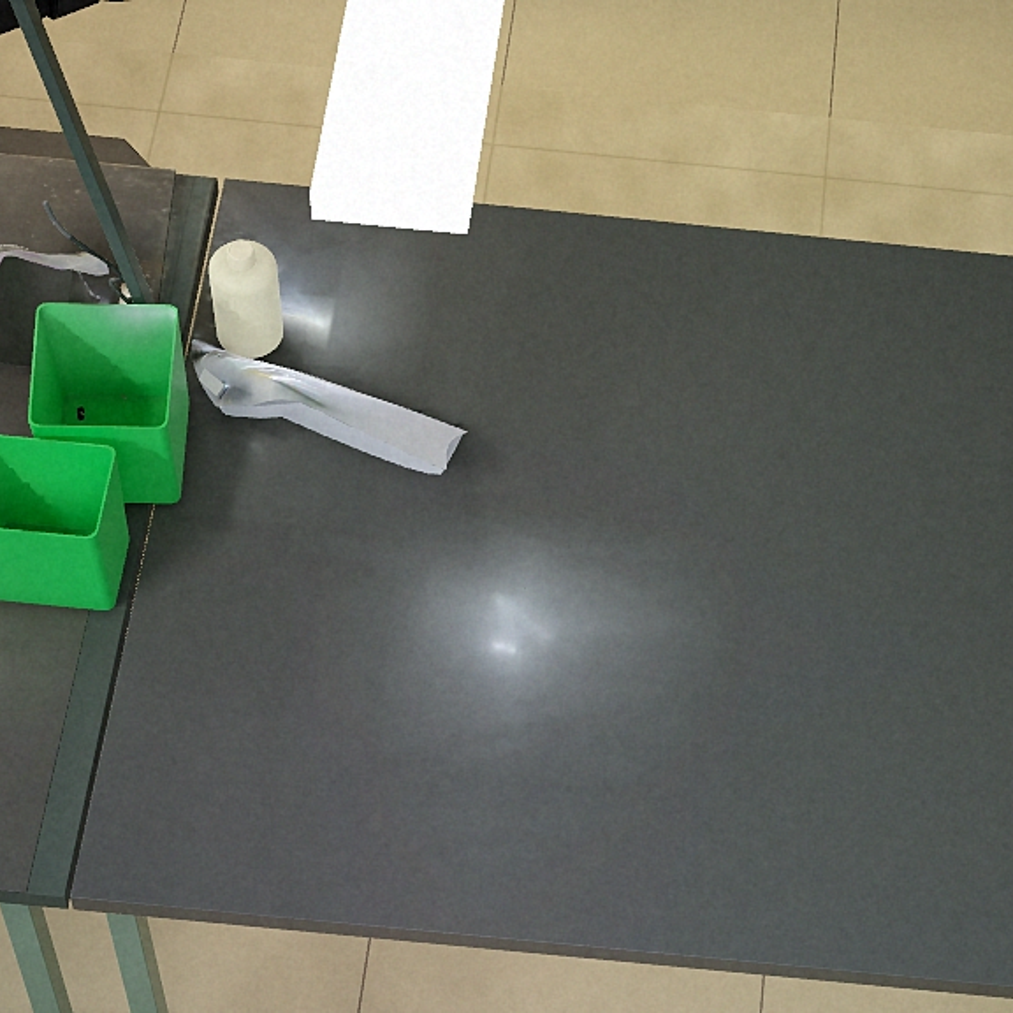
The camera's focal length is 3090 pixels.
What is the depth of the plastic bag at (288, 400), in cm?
445.7
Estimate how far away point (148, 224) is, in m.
4.56
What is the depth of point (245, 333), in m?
4.38
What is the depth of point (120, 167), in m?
4.61
